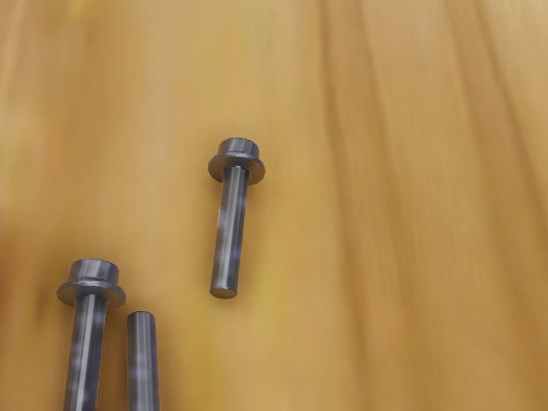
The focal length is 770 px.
What's the camera's distance to the point at column 238, row 259?
161 millimetres

Guess how far the point at column 134, row 402 is from the lens.
135 millimetres

Need depth of the point at column 81, row 322 from the camera.
138 millimetres

